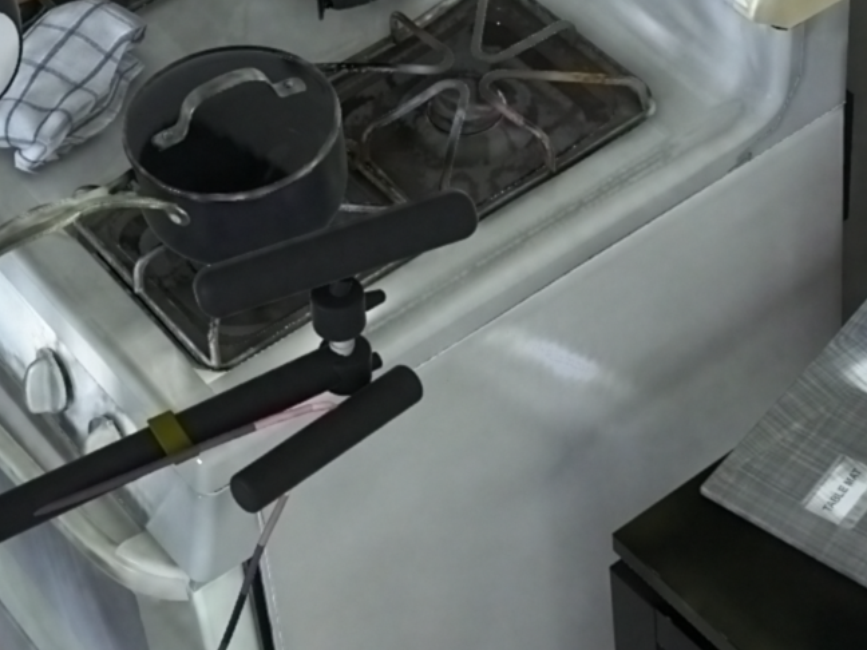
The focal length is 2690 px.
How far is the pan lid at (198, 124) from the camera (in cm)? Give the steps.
Actual size ≈ 16.6 cm
Edges: (122, 124), (338, 124)
Size in the image = 338 - 122 = 216 px
Distance = focal length * actual size / size in the image = 2690 * 16.6 / 216 = 206.7 cm
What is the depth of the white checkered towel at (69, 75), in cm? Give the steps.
Actual size ≈ 16.4 cm
Edges: (18, 167), (111, 1)
Size in the image = sqrt((111 - 18)^2 + (167 - 1)^2) = 190 px
Distance = focal length * actual size / size in the image = 2690 * 16.4 / 190 = 232.2 cm
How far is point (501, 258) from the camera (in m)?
2.059
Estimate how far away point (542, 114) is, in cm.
222.0
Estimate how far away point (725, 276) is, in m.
2.215
